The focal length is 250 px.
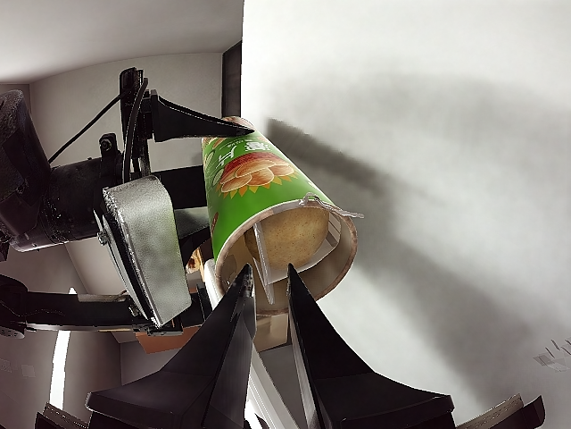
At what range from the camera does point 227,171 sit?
5.29 inches

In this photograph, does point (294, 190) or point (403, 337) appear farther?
point (403, 337)

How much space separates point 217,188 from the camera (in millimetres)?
132

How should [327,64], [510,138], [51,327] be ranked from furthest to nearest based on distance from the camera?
[51,327] > [327,64] > [510,138]

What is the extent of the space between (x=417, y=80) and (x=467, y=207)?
64 millimetres

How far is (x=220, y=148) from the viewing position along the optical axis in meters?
0.170

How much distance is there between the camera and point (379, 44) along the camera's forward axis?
0.109 metres

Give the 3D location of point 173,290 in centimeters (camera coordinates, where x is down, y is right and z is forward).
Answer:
(3.7, -5.4, 10.7)

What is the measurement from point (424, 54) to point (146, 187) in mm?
136

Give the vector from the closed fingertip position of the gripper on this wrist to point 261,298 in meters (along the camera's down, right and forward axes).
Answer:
(0.019, -0.006, 0.020)

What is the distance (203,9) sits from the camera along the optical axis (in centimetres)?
111.5

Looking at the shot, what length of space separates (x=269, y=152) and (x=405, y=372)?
6.65 inches

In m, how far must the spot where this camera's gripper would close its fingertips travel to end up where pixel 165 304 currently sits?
0.054

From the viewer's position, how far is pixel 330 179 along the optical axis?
180 millimetres

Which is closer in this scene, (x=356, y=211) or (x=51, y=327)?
(x=356, y=211)

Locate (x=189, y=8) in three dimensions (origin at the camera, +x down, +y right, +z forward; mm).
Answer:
(-1252, -584, 1063)

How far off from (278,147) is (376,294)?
172mm

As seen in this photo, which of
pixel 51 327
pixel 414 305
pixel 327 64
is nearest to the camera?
pixel 414 305

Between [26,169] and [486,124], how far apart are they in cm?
23.0

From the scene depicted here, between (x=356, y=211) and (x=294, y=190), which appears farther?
(x=356, y=211)

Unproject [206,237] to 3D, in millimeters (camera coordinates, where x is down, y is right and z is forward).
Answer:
(19, -65, 198)

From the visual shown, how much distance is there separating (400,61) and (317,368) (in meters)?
0.137

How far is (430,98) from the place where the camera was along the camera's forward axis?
9.3 centimetres

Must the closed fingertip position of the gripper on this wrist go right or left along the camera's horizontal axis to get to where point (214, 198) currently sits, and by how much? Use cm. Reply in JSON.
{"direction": "left", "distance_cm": 3.1}

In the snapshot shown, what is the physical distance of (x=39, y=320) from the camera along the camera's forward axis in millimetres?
210

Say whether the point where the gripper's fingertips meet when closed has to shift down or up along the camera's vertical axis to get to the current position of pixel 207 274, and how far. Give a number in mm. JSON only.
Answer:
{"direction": "down", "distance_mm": 69}

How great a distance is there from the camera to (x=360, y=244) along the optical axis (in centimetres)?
16.0
